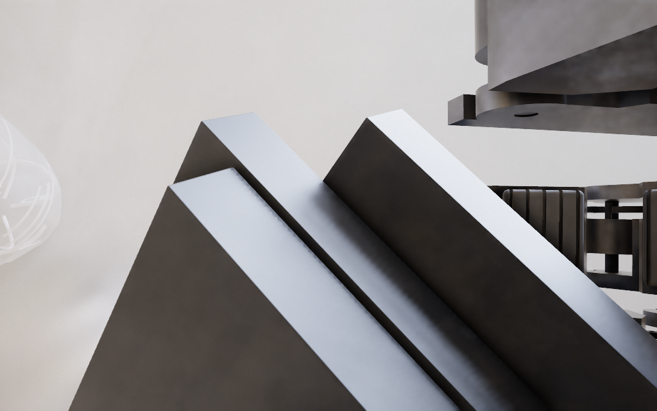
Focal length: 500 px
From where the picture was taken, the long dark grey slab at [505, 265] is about ninety-four millimetres away.
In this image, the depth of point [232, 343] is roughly ninety-one millimetres.
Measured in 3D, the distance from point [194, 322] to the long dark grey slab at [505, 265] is sixty-one millimetres.
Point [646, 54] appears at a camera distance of forty-four millimetres.
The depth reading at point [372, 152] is one hundred four millimetres.
